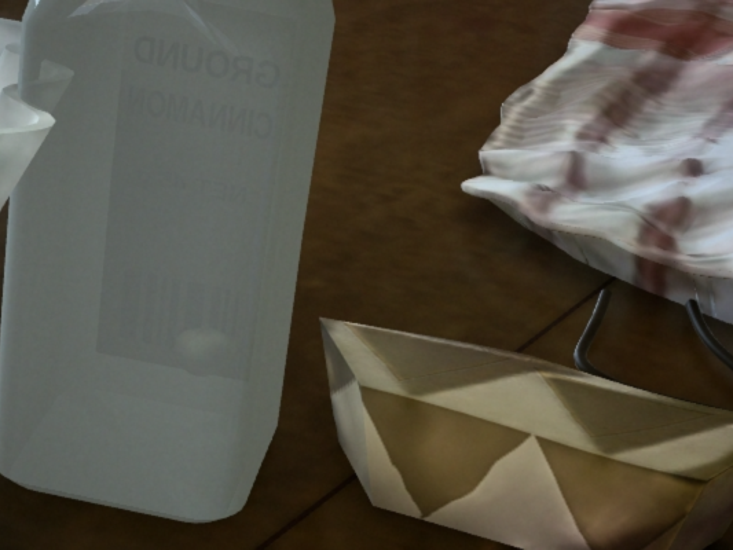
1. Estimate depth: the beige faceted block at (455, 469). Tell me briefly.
Its depth is about 32.6 centimetres.
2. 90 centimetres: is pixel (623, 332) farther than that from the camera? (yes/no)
no
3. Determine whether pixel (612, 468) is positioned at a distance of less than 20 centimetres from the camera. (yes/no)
no
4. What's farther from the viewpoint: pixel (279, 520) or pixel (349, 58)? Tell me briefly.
Pixel (349, 58) is further away.
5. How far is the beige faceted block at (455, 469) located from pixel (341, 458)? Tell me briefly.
Somewhere around 3.0 centimetres.
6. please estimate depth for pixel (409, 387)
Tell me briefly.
Looks like 32.7 centimetres.
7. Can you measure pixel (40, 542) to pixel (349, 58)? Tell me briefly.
Roughly 28.1 centimetres.
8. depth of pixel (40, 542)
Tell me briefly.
It's about 31.2 centimetres away.
